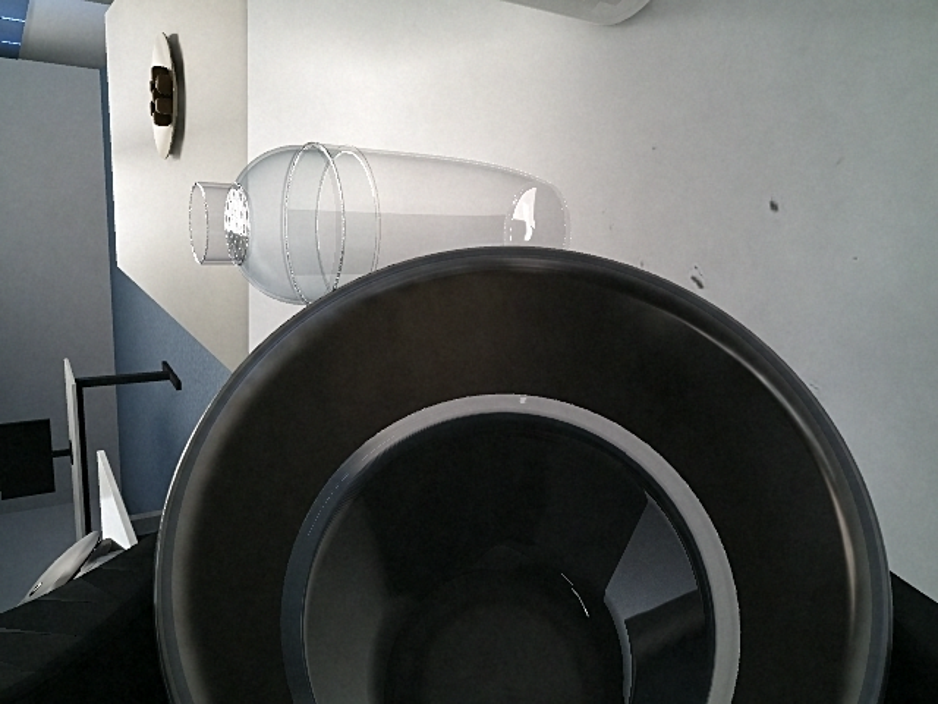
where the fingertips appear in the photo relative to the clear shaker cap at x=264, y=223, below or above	below
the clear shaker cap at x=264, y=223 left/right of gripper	left
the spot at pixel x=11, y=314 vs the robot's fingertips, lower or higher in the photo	higher
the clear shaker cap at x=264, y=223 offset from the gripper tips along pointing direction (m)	0.216
